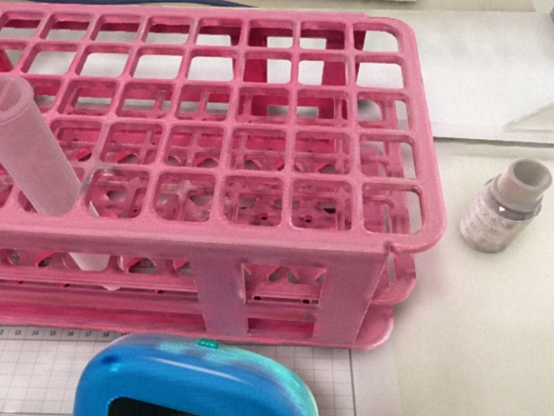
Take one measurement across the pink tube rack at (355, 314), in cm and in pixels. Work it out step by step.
True span ≈ 12.8 cm
Opposite edges: (41, 326), (55, 3)
Span in the image = √((55 - 41)² + (326 - 3)²) = 323 px
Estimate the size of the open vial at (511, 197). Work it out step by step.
True span ≈ 4.3 cm
Opposite edges: (468, 246), (542, 164)
Span in the image = √((542 - 468)² + (246 - 164)²) = 110 px
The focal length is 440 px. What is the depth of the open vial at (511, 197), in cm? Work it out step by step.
Distance = focal length × true span / span in the image = 440 × 4.3 / 110 = 17.2 cm
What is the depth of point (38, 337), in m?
0.176
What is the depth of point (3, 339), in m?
0.176
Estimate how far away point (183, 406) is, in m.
0.118
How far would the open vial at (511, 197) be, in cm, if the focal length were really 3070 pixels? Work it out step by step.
Distance = focal length × true span / span in the image = 3070 × 4.3 / 110 = 120.0 cm
